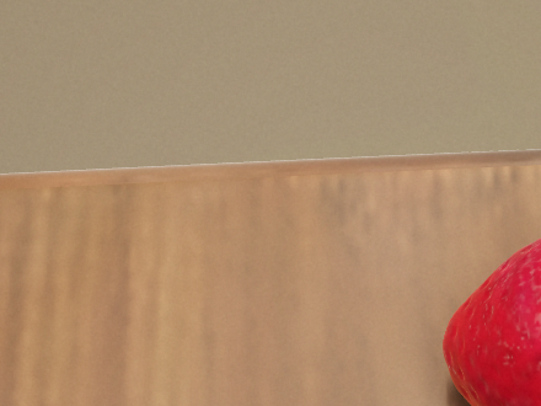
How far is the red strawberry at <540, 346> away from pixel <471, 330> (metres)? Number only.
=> 0.018
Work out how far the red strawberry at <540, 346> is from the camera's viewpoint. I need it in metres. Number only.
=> 0.533
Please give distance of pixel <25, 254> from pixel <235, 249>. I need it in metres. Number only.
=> 0.040
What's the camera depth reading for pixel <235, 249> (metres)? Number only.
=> 0.600
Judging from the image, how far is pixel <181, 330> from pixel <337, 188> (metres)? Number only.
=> 0.045
